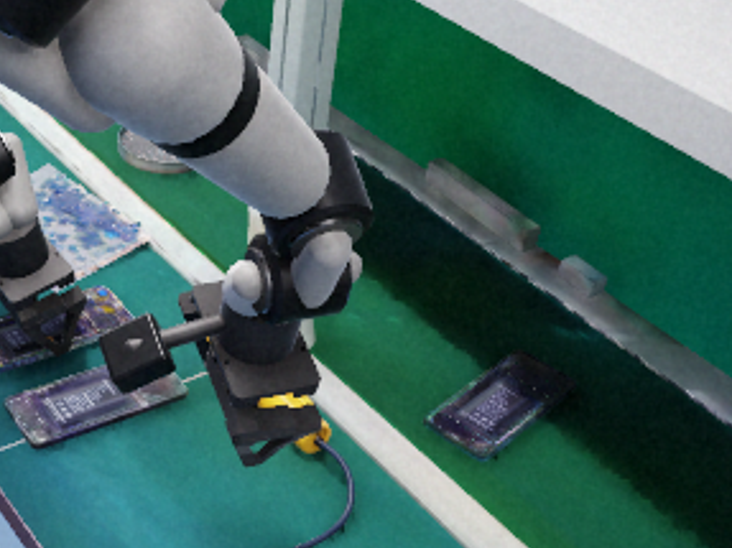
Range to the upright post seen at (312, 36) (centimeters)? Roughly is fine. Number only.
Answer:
104
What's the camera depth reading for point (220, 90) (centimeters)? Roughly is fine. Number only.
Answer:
56
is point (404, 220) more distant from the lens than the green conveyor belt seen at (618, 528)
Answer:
Yep
